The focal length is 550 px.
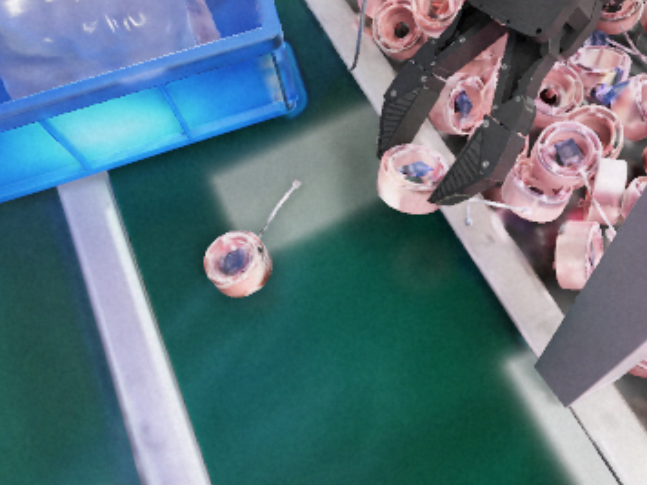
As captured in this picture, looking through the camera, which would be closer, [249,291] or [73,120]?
[249,291]

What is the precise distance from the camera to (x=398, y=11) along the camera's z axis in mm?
566

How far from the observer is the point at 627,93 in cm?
46.1

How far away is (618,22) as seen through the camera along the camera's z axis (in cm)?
52.9

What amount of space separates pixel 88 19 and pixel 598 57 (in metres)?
0.469

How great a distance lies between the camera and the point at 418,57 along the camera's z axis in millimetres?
406

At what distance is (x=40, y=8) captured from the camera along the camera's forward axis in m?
0.466

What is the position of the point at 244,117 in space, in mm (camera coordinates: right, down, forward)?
(-79, -129, 575)

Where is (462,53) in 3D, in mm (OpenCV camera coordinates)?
(102, -138, 391)

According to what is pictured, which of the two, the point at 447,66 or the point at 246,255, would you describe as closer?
the point at 447,66

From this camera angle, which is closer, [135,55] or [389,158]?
[389,158]

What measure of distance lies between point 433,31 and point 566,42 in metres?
0.191

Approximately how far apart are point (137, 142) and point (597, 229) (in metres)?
0.449

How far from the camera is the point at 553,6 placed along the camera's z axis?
1.063 ft

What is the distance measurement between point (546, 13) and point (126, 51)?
37.1cm

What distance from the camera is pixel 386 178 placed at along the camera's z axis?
1.331ft

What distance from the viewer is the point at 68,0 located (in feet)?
1.570

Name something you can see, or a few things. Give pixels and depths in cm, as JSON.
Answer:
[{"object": "pink housing", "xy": [415, 164], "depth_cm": 42.1}]
